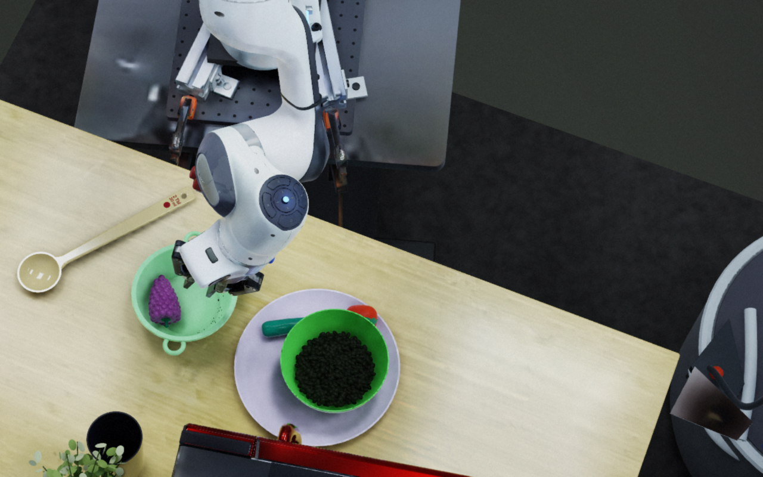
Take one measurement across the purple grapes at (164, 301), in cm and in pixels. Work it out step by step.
Physical span ≈ 4.4 cm
Opposite edges: (149, 301), (178, 301)
Span in pixels = 178 - 149 = 29 px
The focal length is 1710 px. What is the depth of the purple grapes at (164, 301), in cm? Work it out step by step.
Distance = focal length · physical span / span in pixels = 1710 · 4.4 / 29 = 259.4 cm
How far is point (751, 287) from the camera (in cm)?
310.3
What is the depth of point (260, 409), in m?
2.515
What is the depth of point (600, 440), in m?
2.519
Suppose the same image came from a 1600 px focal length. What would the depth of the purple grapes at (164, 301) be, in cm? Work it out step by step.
Distance = focal length · physical span / span in pixels = 1600 · 4.4 / 29 = 242.8 cm
